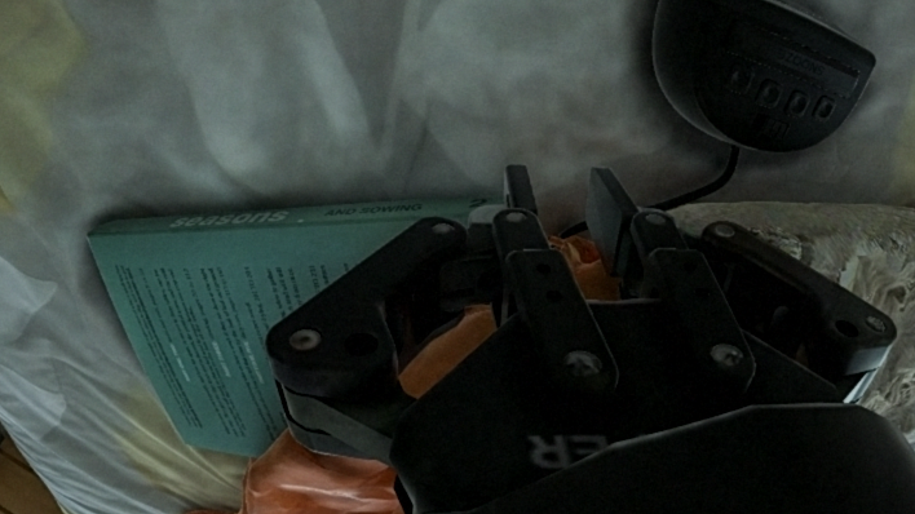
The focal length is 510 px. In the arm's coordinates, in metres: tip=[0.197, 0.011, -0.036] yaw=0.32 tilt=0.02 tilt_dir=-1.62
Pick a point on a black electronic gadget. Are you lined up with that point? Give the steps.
Black electronic gadget: pixel (745, 74)
Spot straight below the gripper: (542, 150)
Offset right in the picture ≈ 0.071 m
Offset up in the picture ≈ 0.044 m
Picture right, in the arm's axes = (cos(yaw), sin(yaw)) = (cos(0.32), sin(0.32)) = (0.949, 0.315)
Picture up, in the arm's axes = (-sin(yaw), cos(yaw)) = (-0.315, 0.949)
Move = offset right × picture right + offset up × picture up = 0.071 × (0.949, 0.315) + 0.044 × (-0.315, 0.949) = (0.054, 0.064) m
New position = tip + move = (0.197, 0.011) + (0.054, 0.064) = (0.251, 0.075) m
Distance to move = √(0.054² + 0.064²) = 0.084 m
Lined up (within 0.02 m)? 0.084 ≥ 0.02, so no
